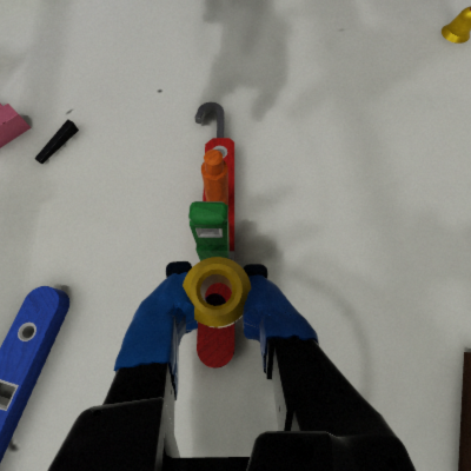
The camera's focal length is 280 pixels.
(1) How far back from the lens is the orange peg at (219, 179)? A rough figure will do.
Solution: 16 cm
(2) How far must the jaws travel forward to reach the level of the bell? A rough figure will do.
Solution: 26 cm
(3) Say how the jaws should travel, in their own frame, to arrive at the blue bar at (27, 339). A rough figure will do.
Solution: 12 cm to the left / 7 cm down / 3 cm forward
(4) Please estimate how far the green bar at (204, 232) lies ahead of the gripper tips along its pointing axis. A rough figure will do.
Solution: 2 cm
(5) Need depth of the wedge from the camera. A rough figure will do.
Solution: 24 cm
(6) Please state the horizontal and vertical adjustment that aligns the gripper's axis with the bell. A rough figure will do.
Solution: 23 cm to the right / 10 cm up
(7) What planar nudge makes the fingers point straight at the wedge? A rough figure will do.
Solution: 14 cm to the left / 2 cm up
